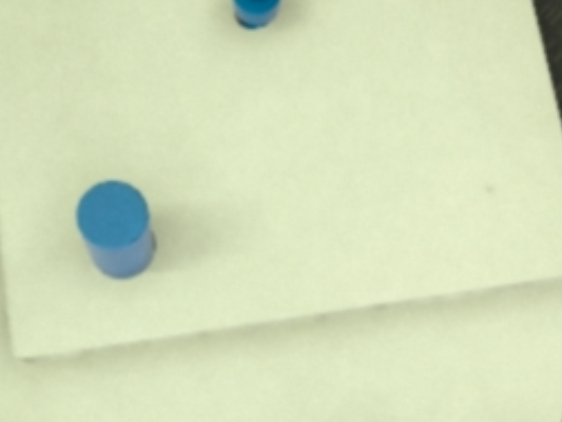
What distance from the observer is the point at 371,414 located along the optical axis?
0.293m

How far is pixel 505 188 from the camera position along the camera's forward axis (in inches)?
11.66

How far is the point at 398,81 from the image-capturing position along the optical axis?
0.986 ft

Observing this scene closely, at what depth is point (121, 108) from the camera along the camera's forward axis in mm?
292

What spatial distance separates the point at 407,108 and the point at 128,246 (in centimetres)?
9.2

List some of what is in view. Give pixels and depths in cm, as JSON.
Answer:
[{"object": "blue peg", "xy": [121, 206], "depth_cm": 24.8}]

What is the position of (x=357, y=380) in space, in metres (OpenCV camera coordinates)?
(0.020, 0.044, 0.294)

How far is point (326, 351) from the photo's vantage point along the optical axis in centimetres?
29.5

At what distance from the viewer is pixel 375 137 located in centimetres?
29.6

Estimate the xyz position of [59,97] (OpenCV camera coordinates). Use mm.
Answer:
(-59, -30, 292)

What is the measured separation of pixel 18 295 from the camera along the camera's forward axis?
0.278 meters

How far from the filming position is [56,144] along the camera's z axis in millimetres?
289
